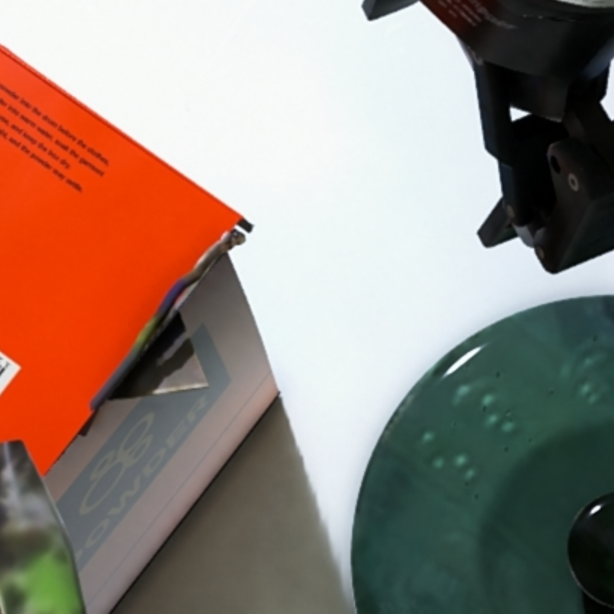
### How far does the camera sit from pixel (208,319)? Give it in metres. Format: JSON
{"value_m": 0.723}

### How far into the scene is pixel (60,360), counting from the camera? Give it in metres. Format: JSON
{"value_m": 0.653}

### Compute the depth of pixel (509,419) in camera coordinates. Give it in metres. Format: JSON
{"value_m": 0.898}

